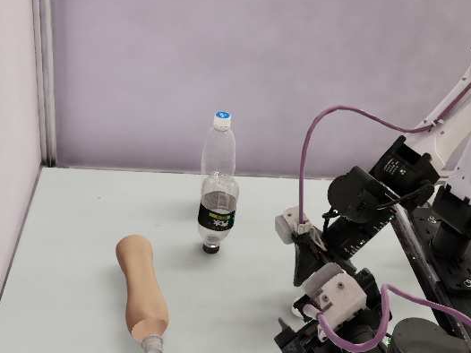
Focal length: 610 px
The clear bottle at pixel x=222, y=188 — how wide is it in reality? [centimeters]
Probably around 6.1 centimeters.

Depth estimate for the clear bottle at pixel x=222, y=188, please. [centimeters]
101.1 centimeters from the camera.

